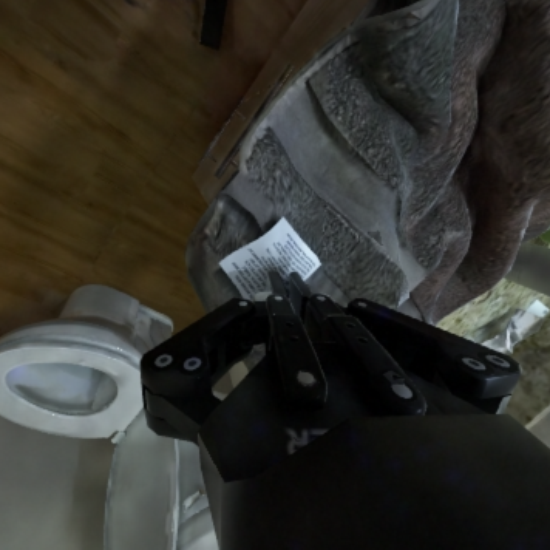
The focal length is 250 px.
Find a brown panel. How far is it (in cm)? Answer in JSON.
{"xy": [227, 121], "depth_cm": 64.1}
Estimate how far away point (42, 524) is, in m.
0.813
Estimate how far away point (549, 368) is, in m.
0.401
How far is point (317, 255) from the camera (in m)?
0.192
